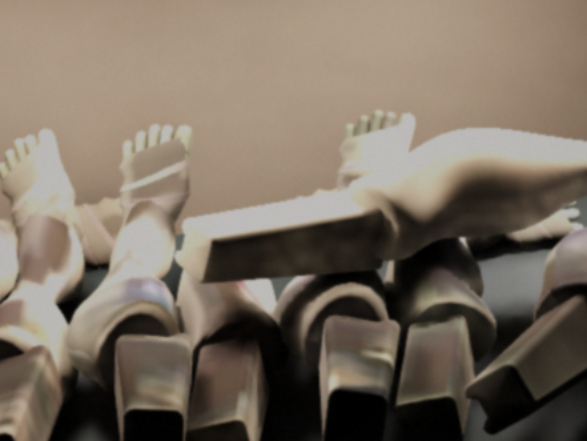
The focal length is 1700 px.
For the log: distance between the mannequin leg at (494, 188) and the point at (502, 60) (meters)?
approximately 0.215 meters
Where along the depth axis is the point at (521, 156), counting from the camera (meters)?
approximately 0.667 meters
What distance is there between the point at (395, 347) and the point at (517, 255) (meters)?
approximately 0.219 meters
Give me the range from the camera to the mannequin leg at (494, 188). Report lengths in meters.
approximately 0.658 meters
